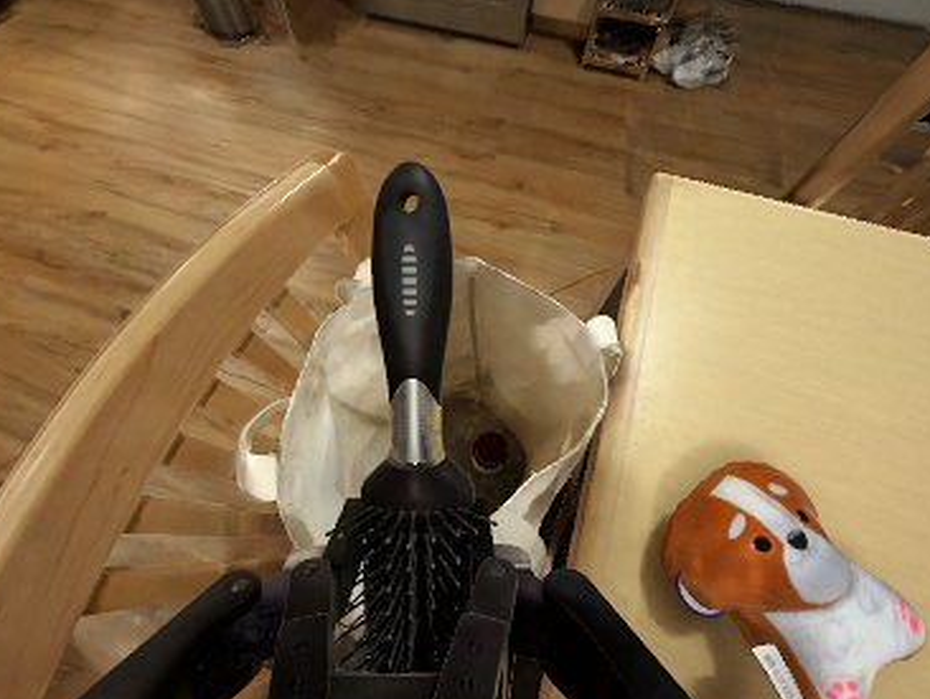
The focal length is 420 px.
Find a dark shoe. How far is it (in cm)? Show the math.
Location: (633, 44)
Edges: (597, 38), (652, 44)
Size in the image = sqrt((652 - 597)^2 + (44 - 38)^2) = 55 px
Physical size: about 20.9 cm
Depth = focal length * physical size / size in the image = 420 * 20.9 / 55 = 159.6 cm
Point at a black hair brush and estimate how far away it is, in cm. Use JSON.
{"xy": [423, 598], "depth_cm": 15.9}
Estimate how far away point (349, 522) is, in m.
0.150
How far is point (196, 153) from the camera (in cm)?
153.6
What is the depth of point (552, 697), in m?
0.266
